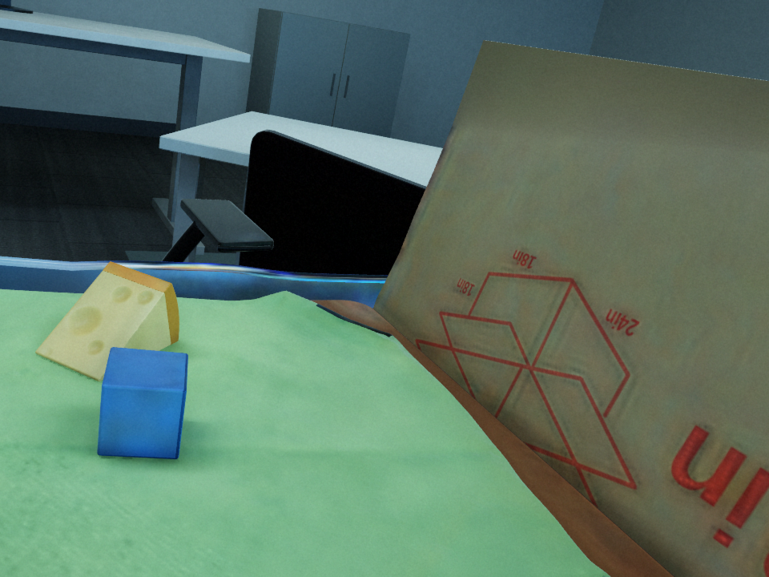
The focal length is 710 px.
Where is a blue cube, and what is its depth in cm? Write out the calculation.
Location: (159, 408)
Endpoints: (139, 457), (146, 350)
Span in pixels = sqrt((146 - 139)**2 + (457 - 350)**2) = 107 px
True span ~ 3.9 cm
Depth = focal length * true span / span in pixels = 710 * 3.9 / 107 = 25.9 cm
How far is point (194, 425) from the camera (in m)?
0.276
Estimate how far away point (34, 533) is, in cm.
20.9
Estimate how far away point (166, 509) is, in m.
0.228
